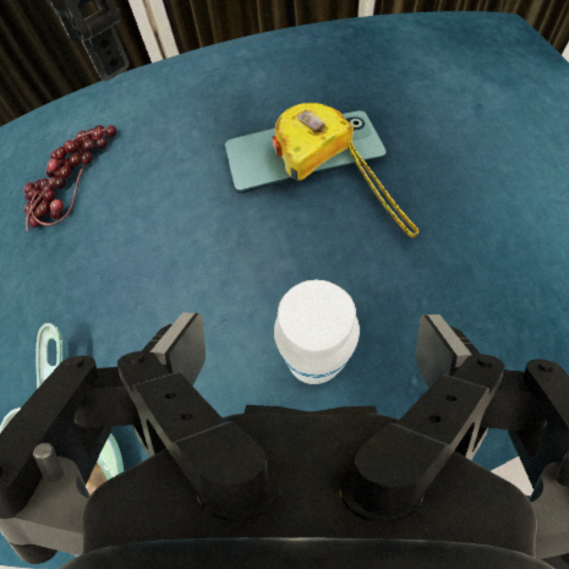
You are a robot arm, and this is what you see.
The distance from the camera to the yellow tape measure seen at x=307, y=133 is 35 cm.
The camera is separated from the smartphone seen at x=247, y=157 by 38 cm.
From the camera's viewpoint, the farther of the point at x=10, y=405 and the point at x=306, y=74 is the point at x=306, y=74.
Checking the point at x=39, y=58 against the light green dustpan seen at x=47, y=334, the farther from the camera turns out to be the point at x=39, y=58.
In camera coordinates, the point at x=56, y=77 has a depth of 68 cm.
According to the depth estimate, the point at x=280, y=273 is 34 cm from the camera.
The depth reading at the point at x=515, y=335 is 30 cm.
